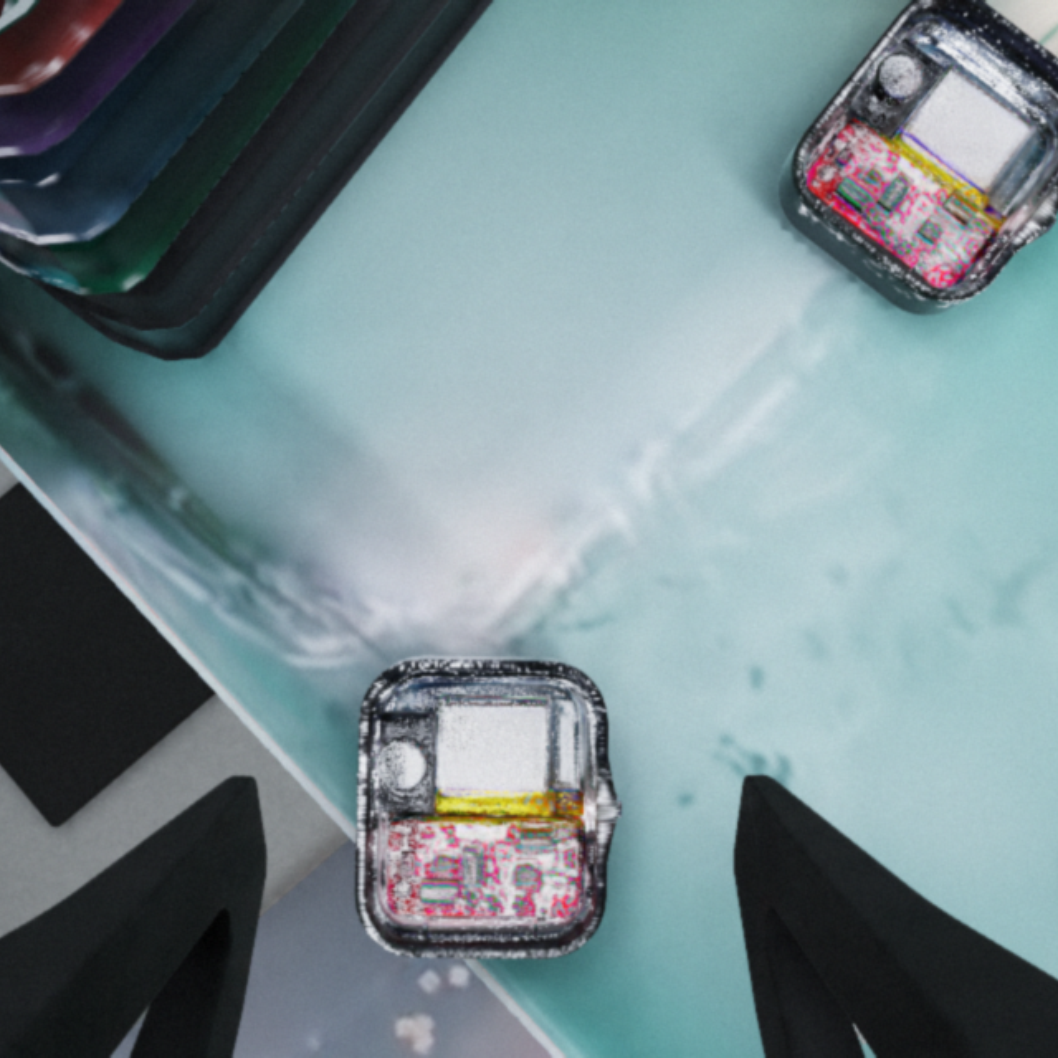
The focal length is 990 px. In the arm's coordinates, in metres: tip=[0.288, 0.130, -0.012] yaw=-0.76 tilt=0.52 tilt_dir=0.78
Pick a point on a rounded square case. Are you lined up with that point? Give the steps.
Rounded square case: at (476, 842)
Going straight down, the gripper lands at: (499, 762)
Offset right in the image ≈ -0.003 m
Offset up in the image ≈ -0.011 m
Image right, in the arm's axes = (cos(yaw), sin(yaw)) = (cos(-0.76), sin(-0.76)) = (0.725, -0.689)
Image up, in the arm's axes = (-sin(yaw), cos(yaw)) = (0.689, 0.725)
Move = offset right · image right + offset up · image up = -0.003 · (0.725, -0.689) + (-0.011) · (0.689, 0.725) = (-0.010, -0.006) m
Goal = tip + move = (0.288, 0.130) + (-0.010, -0.006) = (0.278, 0.124) m
Length of the move = √((-0.010)² + (-0.006)²) = 0.012 m
Lined up (within 0.02 m)? 0.012 < 0.02, so yes
